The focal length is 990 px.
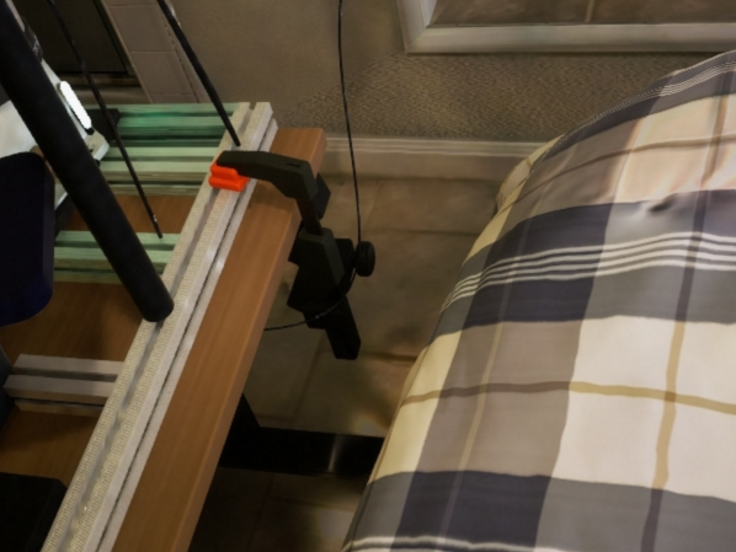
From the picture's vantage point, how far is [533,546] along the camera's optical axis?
0.740m

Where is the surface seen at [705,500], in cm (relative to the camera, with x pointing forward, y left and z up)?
(72.9, -24.9, -16.6)

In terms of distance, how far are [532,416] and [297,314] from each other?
1098 millimetres

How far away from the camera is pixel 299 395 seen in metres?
1.759

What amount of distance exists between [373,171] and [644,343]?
1.288 m

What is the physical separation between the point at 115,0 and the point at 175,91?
0.224 meters

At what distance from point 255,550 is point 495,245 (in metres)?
0.794

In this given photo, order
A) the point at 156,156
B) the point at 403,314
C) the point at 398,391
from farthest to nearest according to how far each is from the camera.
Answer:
1. the point at 403,314
2. the point at 398,391
3. the point at 156,156

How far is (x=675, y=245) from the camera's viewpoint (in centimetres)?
88.5

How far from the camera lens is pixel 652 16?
166.9cm

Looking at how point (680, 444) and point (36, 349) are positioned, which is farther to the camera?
point (36, 349)

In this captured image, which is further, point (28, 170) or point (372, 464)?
point (372, 464)

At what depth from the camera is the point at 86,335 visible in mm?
951

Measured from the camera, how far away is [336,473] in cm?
152.7

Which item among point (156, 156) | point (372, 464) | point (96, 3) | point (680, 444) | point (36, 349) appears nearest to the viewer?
point (680, 444)

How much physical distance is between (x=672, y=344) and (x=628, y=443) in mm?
102

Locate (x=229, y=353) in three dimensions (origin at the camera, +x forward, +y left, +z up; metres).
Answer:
(0.901, 0.127, -0.071)

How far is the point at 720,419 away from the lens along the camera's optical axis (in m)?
0.767

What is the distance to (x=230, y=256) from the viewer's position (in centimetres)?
98.4

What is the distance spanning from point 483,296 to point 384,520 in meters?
0.253

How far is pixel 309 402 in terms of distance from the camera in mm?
1744

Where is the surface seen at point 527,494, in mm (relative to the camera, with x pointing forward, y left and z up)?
(775, -125, -172)

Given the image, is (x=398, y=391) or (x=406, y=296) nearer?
(x=398, y=391)
